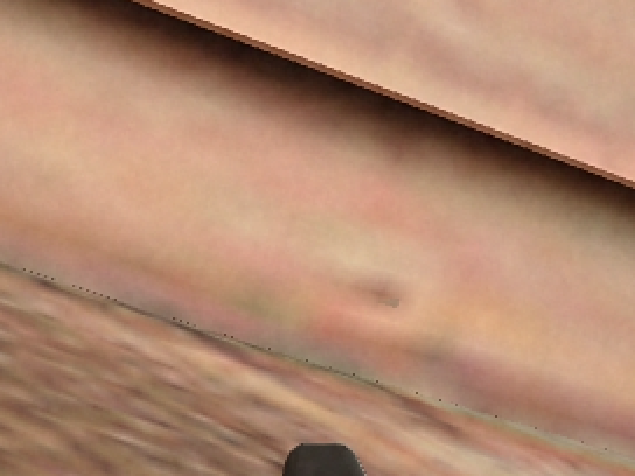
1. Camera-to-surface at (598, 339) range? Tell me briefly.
Estimated at 14.0 cm.
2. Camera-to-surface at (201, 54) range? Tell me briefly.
Estimated at 12.3 cm.
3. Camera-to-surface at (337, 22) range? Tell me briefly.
Estimated at 11.6 cm.
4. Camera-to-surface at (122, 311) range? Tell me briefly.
Estimated at 12.2 cm.
